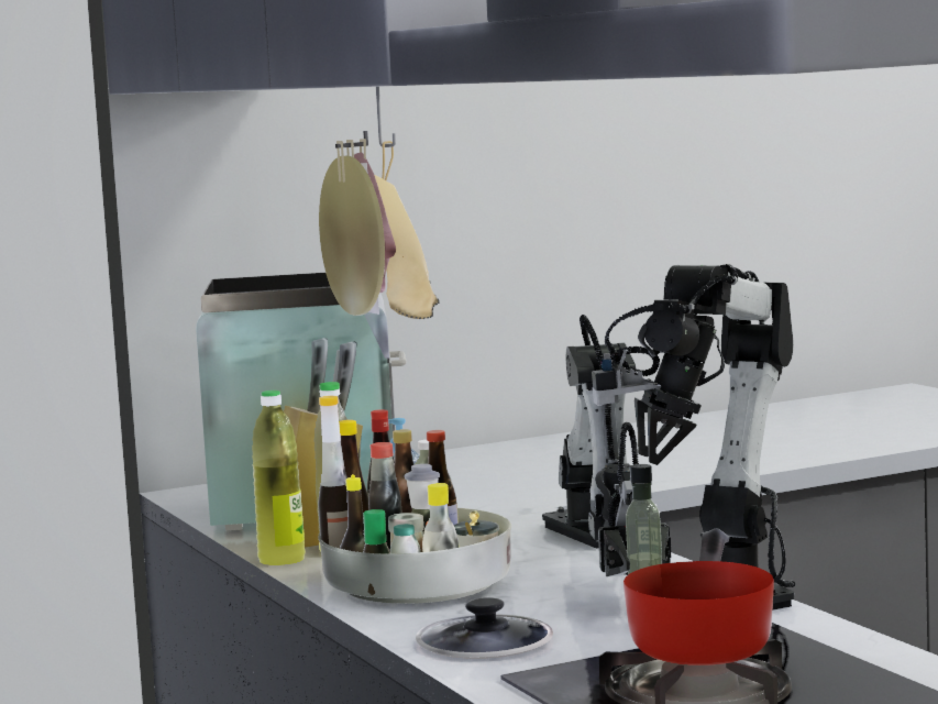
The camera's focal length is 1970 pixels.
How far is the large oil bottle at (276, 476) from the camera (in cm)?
325.3
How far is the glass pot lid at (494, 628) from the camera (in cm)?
282.3
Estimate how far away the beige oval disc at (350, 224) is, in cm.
272.0
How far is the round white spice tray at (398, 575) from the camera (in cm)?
301.7
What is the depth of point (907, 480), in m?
3.891
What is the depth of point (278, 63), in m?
2.904
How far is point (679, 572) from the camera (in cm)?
258.4
